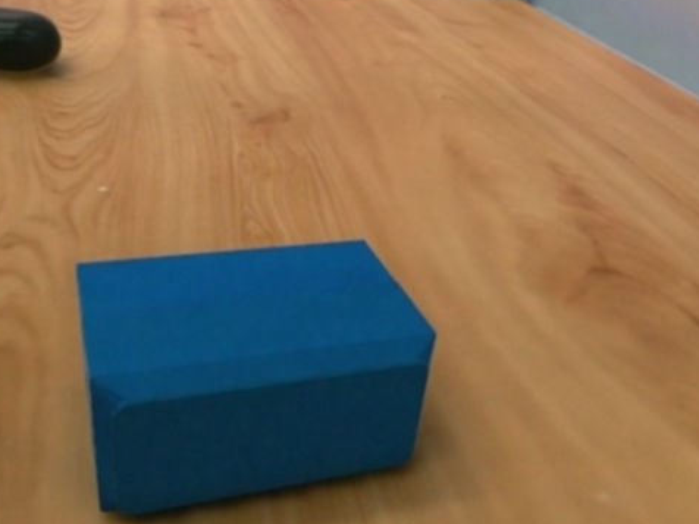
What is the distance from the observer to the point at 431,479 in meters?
0.161

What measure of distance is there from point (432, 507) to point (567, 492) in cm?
3.0

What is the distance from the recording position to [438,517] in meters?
0.152

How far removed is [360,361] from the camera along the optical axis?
0.472 ft

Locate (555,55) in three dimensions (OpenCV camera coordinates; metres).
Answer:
(0.127, -0.127, 0.487)

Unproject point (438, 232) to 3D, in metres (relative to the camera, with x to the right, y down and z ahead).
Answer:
(0.029, -0.010, 0.259)

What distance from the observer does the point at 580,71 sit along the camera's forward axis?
45.9cm

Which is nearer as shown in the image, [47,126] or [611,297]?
[611,297]

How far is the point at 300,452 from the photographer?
5.81 inches

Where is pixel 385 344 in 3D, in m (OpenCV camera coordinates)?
(0.007, 0.015, 0.147)

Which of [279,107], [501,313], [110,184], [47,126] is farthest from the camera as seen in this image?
[279,107]

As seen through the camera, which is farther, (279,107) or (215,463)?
(279,107)

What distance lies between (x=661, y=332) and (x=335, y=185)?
0.398 ft

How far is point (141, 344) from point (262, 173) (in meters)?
0.155

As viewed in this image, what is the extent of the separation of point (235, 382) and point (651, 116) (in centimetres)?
32.4

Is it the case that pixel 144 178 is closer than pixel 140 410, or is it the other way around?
pixel 140 410

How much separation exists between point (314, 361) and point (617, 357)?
10.1cm

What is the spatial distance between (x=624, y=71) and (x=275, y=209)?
29.5 centimetres

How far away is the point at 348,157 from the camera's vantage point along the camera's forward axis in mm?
308

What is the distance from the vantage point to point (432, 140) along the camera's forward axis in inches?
13.17

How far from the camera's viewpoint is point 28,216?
0.240m

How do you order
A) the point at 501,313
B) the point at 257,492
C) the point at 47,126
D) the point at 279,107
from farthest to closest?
the point at 279,107 > the point at 47,126 > the point at 501,313 > the point at 257,492

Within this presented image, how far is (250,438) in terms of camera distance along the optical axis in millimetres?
141
